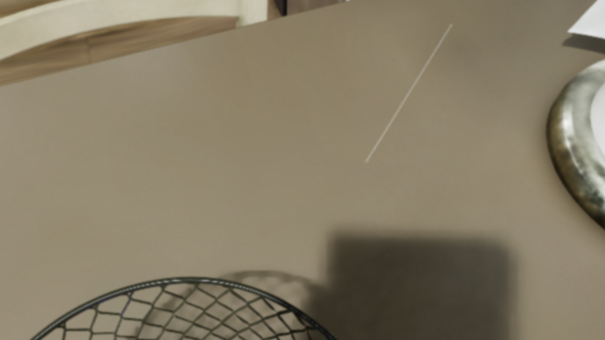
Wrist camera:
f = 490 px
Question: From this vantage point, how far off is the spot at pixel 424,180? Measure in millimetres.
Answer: Looking through the camera, the spot at pixel 424,180 is about 353 mm away.

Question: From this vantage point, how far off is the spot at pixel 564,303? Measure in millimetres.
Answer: Looking through the camera, the spot at pixel 564,303 is about 310 mm away.

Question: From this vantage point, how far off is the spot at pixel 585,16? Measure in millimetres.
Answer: Looking through the camera, the spot at pixel 585,16 is about 380 mm away.

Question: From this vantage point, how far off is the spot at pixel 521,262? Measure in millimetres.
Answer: Looking through the camera, the spot at pixel 521,262 is about 323 mm away.

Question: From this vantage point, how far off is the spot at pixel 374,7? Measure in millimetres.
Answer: Looking through the camera, the spot at pixel 374,7 is about 450 mm away.

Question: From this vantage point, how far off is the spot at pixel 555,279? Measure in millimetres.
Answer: Looking through the camera, the spot at pixel 555,279 is about 318 mm away.

